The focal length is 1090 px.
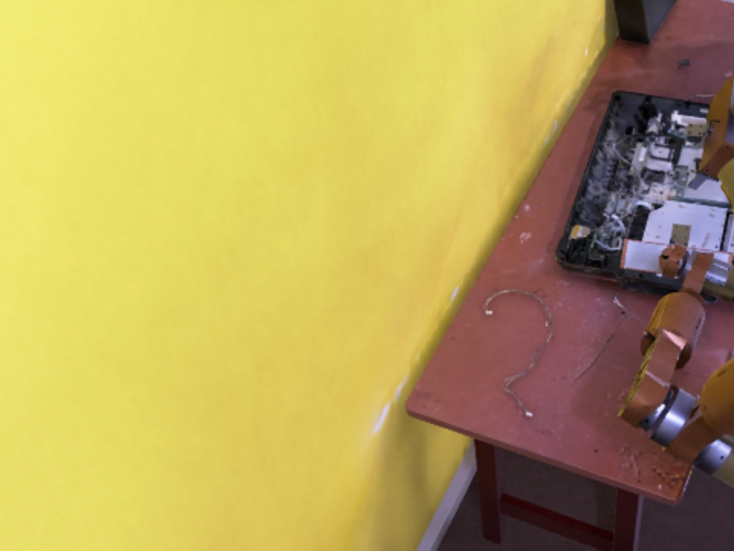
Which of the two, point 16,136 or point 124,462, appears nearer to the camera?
point 16,136

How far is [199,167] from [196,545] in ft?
1.539

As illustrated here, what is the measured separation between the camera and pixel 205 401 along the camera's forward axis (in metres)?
1.208

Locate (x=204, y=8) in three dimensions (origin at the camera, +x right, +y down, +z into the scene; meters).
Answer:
(-0.151, -0.248, 1.014)

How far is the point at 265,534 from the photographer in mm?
1440

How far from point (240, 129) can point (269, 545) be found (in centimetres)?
61.4

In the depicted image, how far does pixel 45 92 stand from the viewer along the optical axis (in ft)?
2.815

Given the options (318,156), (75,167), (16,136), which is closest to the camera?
(16,136)

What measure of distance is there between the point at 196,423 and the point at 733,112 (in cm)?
103.3

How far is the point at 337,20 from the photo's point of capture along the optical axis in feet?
4.087

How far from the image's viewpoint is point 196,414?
119.7 cm

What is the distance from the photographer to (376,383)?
165.6 cm

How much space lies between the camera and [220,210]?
1132 mm

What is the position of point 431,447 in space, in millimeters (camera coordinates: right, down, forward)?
(119, 315, 1986)

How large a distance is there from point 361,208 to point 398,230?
0.144 m

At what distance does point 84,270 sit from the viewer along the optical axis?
3.148ft

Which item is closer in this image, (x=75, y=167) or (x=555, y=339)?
(x=75, y=167)

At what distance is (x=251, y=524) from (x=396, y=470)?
492 mm

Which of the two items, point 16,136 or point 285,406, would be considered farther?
point 285,406

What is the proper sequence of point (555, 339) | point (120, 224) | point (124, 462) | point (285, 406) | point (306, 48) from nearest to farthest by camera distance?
point (120, 224) < point (124, 462) < point (306, 48) < point (285, 406) < point (555, 339)

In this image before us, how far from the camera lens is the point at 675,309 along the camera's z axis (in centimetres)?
128.5

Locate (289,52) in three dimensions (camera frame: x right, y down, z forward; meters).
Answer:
(-0.083, -0.239, 1.171)

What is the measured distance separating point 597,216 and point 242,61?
38.77 inches
